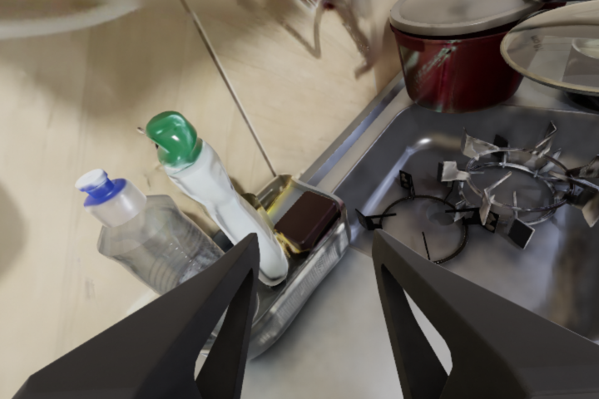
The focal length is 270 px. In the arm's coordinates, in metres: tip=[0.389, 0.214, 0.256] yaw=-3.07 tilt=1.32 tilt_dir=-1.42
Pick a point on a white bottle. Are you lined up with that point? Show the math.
White bottle: at (236, 220)
Spot straight below the gripper: (381, 370)
Error right in the picture ≈ -0.093 m
Error up in the picture ≈ 0.091 m
Picture right, in the arm's axes = (cos(yaw), sin(yaw)) = (cos(-3.07), sin(-3.07)) = (-0.997, -0.072)
Picture up, in the arm's axes = (-sin(yaw), cos(yaw)) = (0.072, -0.997)
Move = error right × picture right + error up × picture up = -0.093 × (-0.997, -0.072) + 0.091 × (0.072, -0.997) = (0.099, -0.084) m
New position = tip + move = (0.389, 0.214) + (0.099, -0.084) = (0.488, 0.130) m
Length of the move = √(0.099² + (-0.084)²) = 0.130 m
Lined up (within 0.02 m)? 0.130 ≥ 0.02, so no
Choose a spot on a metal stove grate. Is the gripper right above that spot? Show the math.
Metal stove grate: at (594, 210)
Spot straight below the gripper: (381, 370)
Error right in the picture ≈ 0.315 m
Error up in the picture ≈ 0.155 m
Picture right, in the arm's axes = (cos(yaw), sin(yaw)) = (cos(-3.07), sin(-3.07)) = (-0.997, -0.072)
Picture up, in the arm's axes = (-sin(yaw), cos(yaw)) = (0.072, -0.997)
Move = error right × picture right + error up × picture up = 0.315 × (-0.997, -0.072) + 0.155 × (0.072, -0.997) = (-0.303, -0.177) m
New position = tip + move = (0.389, 0.214) + (-0.303, -0.177) = (0.086, 0.037) m
Length of the move = √((-0.303)² + (-0.177)²) = 0.351 m
Lined up (within 0.02 m)? 0.351 ≥ 0.02, so no
